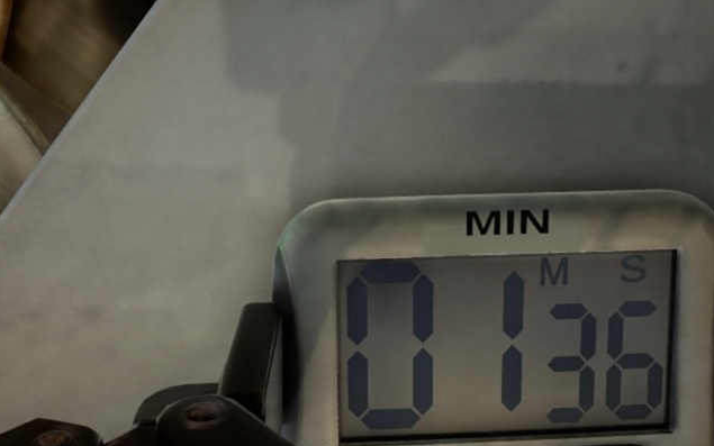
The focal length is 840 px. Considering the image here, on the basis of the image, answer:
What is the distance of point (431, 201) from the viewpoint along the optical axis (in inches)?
5.98

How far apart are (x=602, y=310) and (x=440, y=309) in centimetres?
3.0

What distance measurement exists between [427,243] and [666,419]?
2.25 inches

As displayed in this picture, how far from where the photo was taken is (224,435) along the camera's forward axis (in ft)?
0.350

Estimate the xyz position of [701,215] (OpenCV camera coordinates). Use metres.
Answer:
(0.062, -0.001, 0.152)

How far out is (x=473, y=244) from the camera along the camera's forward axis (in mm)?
151

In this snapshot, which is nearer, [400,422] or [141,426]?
[141,426]

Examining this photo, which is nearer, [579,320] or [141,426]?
[141,426]

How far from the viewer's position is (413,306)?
0.502 feet

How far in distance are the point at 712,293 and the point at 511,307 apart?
0.121 feet

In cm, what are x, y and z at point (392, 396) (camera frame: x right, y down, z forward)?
(0.7, 3.2, 15.5)

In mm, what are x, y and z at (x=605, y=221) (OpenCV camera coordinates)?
(45, 0, 151)

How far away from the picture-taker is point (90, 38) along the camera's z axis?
25.8 cm

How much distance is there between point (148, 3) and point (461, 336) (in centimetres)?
15.5

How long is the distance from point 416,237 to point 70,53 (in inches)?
6.20

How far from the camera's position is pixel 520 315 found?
154 millimetres

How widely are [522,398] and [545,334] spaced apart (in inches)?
0.51

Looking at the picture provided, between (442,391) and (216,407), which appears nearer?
(216,407)

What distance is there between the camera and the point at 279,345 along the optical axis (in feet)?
0.476

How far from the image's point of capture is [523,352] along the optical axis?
155 millimetres

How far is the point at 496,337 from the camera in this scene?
0.155m
